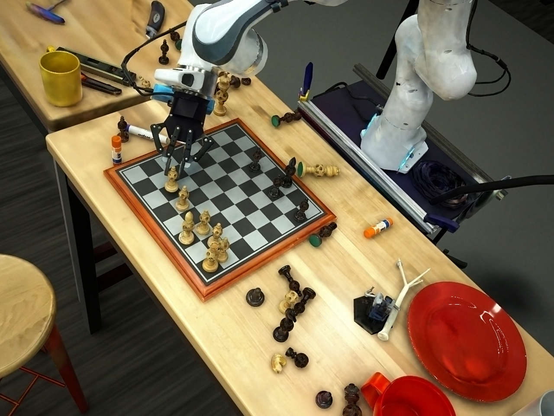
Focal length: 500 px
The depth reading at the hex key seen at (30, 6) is 137.9 centimeters.
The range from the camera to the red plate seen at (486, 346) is 104.1 centimeters.
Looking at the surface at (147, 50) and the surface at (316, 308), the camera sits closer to the surface at (316, 308).
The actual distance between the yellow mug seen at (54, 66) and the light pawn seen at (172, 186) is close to 44.0 centimeters.
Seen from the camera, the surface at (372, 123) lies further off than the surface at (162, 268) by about 44.6 centimeters.
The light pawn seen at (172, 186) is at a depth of 106.5 centimeters.
